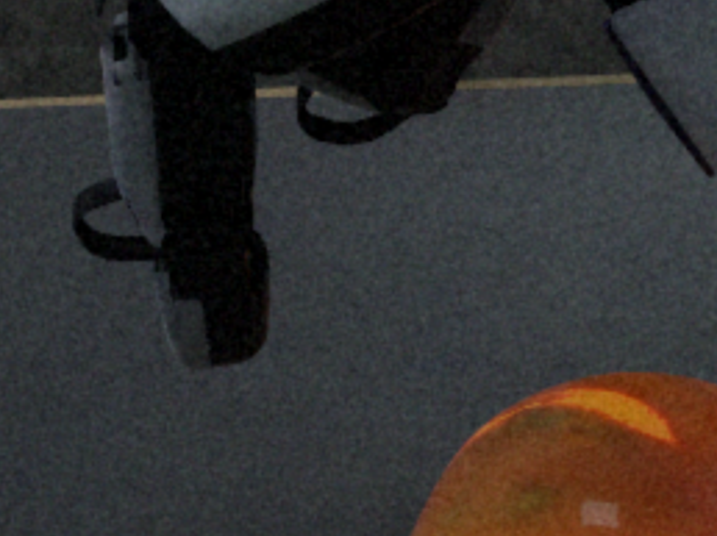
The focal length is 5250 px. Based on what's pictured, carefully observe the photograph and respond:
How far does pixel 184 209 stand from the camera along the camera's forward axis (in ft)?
3.23

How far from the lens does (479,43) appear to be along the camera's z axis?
98.7 centimetres

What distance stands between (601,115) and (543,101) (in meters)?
0.01

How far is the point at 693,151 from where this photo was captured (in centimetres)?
95.1

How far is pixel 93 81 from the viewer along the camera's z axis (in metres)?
2.57

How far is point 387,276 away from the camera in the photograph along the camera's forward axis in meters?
1.17

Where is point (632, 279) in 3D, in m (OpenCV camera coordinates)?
(0.061, 0.002, 1.172)

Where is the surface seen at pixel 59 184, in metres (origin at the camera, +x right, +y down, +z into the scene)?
(-0.068, -0.019, 1.199)

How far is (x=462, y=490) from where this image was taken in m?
1.03

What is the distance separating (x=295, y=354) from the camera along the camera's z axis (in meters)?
1.15

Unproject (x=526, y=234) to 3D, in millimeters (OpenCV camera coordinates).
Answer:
(38, -8, 1185)

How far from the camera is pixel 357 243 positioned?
1.18 m

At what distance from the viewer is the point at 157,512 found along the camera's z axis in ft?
3.63
